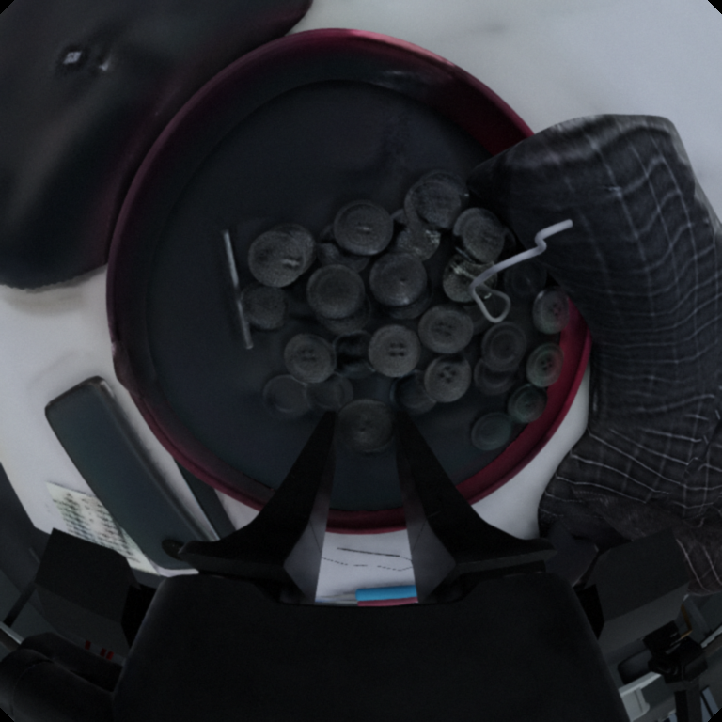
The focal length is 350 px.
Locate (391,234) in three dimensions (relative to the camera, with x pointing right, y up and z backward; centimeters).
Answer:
(1.3, 5.3, -13.7)

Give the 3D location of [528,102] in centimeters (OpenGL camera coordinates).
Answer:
(8.1, 12.5, -12.1)

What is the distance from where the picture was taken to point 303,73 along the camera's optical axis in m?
0.110

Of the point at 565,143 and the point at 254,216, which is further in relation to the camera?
the point at 254,216

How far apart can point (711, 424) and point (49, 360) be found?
0.413 m

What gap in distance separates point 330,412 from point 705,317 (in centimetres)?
17.8

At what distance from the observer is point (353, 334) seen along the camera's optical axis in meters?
0.155

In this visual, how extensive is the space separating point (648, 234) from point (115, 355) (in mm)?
225

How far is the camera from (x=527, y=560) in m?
0.070

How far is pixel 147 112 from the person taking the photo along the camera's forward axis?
111mm

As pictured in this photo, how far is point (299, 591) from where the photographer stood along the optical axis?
8.5 cm

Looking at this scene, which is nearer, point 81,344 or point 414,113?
point 414,113

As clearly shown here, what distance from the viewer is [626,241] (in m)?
0.086

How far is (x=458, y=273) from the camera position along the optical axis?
0.142 metres

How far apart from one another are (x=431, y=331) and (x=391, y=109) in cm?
10.3

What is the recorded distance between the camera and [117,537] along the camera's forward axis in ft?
0.727

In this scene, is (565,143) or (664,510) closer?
(565,143)
